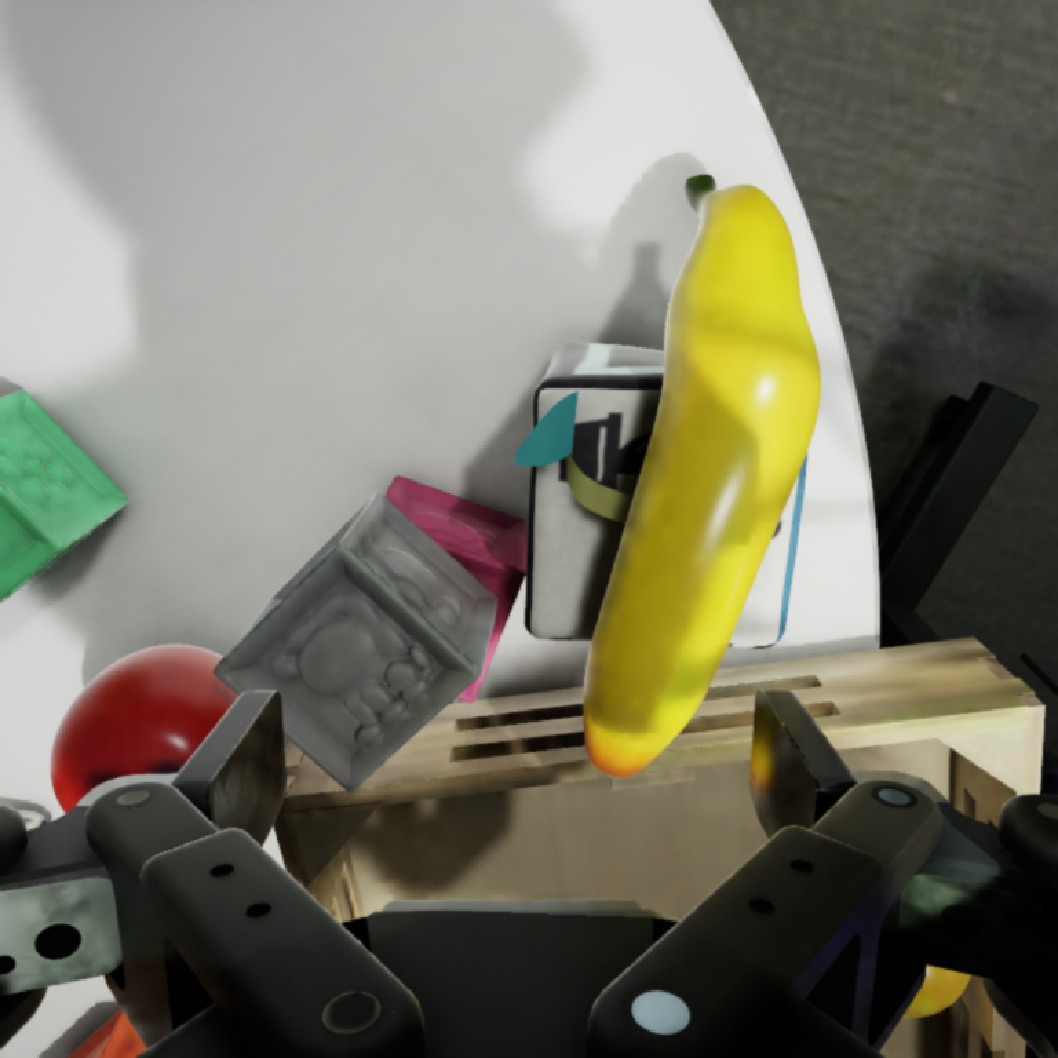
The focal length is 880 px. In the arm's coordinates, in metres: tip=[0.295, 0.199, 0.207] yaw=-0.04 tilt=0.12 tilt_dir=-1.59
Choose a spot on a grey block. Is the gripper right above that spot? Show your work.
Grey block: at (382, 677)
Where the gripper would land: (522, 473)
Error right in the picture ≈ -0.039 m
Error up in the picture ≈ -0.029 m
Picture right, in the arm's axes = (cos(yaw), sin(yaw)) = (cos(-0.04), sin(-0.04)) = (0.999, -0.040)
Picture up, in the arm's axes = (-sin(yaw), cos(yaw)) = (0.040, 0.999)
Move = error right · picture right + error up · picture up = -0.039 · (0.999, -0.040) + (-0.029) · (0.040, 0.999) = (-0.040, -0.027) m
New position = tip + move = (0.295, 0.199) + (-0.040, -0.027) = (0.255, 0.172) m
Length of the move = √((-0.040)² + (-0.027)²) = 0.048 m
Lined up (within 0.02 m)? 0.048 ≥ 0.02, so no
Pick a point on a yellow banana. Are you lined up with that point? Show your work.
Yellow banana: at (747, 338)
Where the gripper would land: (522, 473)
Error right in the picture ≈ 0.055 m
Error up in the picture ≈ 0.064 m
Picture right, in the arm's axes = (cos(yaw), sin(yaw)) = (cos(-0.04), sin(-0.04)) = (0.999, -0.040)
Picture up, in the arm's axes = (-sin(yaw), cos(yaw)) = (0.040, 0.999)
Move = error right · picture right + error up · picture up = 0.055 · (0.999, -0.040) + 0.064 · (0.040, 0.999) = (0.058, 0.062) m
New position = tip + move = (0.295, 0.199) + (0.058, 0.062) = (0.353, 0.261) m
Length of the move = √(0.058² + 0.062²) = 0.085 m
Lined up (within 0.02 m)? 0.085 ≥ 0.02, so no
